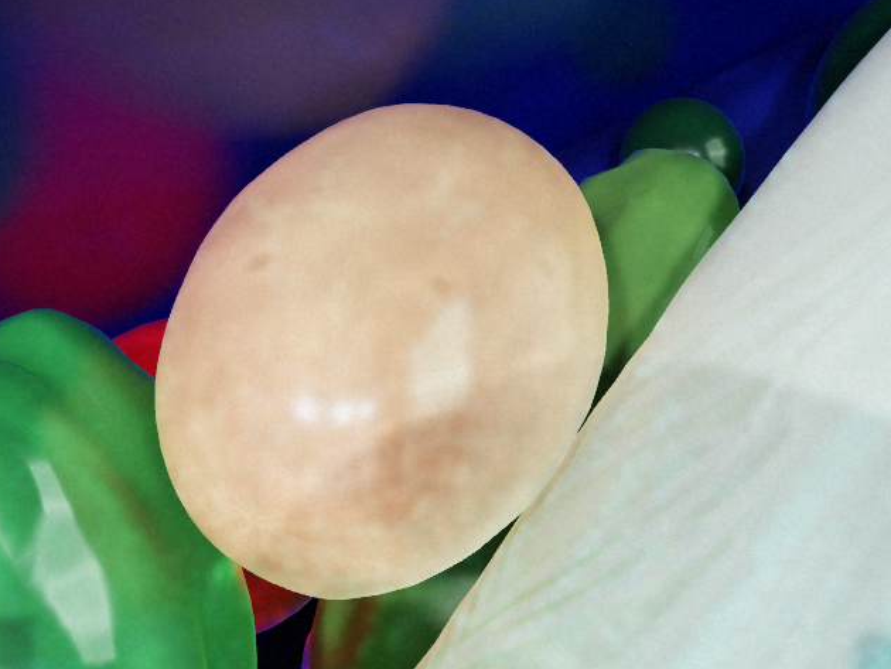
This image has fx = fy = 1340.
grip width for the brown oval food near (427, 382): 5.3 cm
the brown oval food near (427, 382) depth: 15.1 cm
